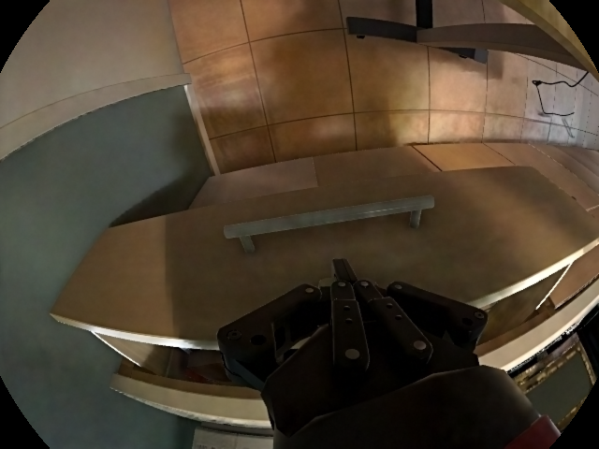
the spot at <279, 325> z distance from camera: 0.09 meters
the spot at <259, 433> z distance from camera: 0.31 meters
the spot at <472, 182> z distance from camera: 0.25 meters
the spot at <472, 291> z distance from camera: 0.14 meters
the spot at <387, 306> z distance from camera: 0.09 meters
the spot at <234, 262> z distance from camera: 0.21 meters
